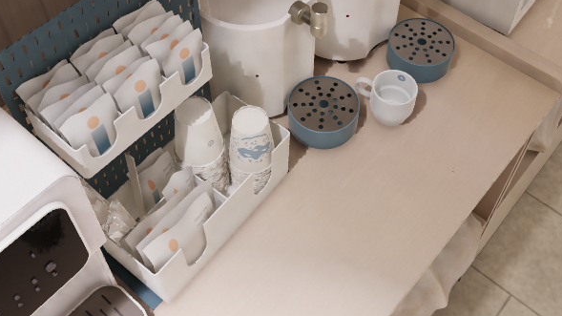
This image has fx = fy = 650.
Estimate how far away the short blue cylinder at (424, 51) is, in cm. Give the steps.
Physical size ≈ 11.6 cm
Opposite edges: (388, 39), (451, 60)
Apparent size = √((451 − 388)² + (60 − 39)²) = 66 px
Distance from the camera = focal length × physical size / apparent size = 650 × 11.6 / 66 = 114.2 cm
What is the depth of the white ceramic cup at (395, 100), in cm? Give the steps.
Physical size ≈ 8.5 cm
Opposite edges: (378, 74), (407, 117)
Apparent size = √((407 − 378)² + (117 − 74)²) = 52 px
Distance from the camera = focal length × physical size / apparent size = 650 × 8.5 / 52 = 106.2 cm
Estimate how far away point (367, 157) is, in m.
1.069
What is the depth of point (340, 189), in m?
1.029
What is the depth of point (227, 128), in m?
1.088
